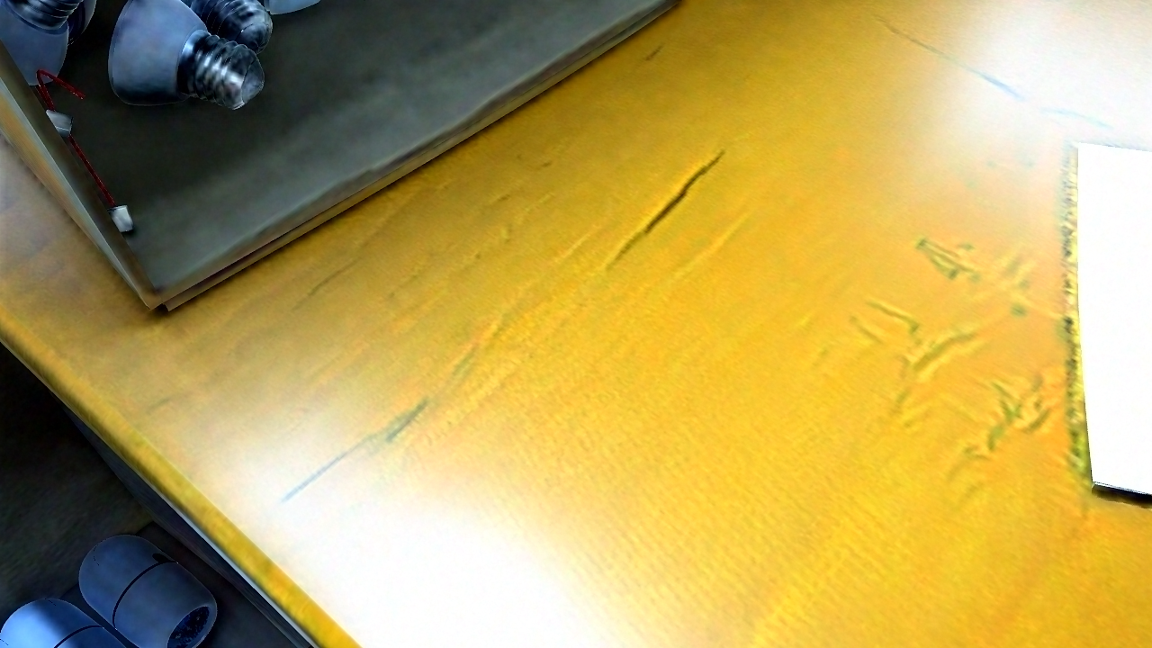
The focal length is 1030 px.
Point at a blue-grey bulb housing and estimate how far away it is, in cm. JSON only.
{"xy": [166, 44], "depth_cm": 39.5}
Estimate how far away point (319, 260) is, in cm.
38.2
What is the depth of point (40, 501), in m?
0.822
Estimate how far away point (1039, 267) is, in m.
0.368
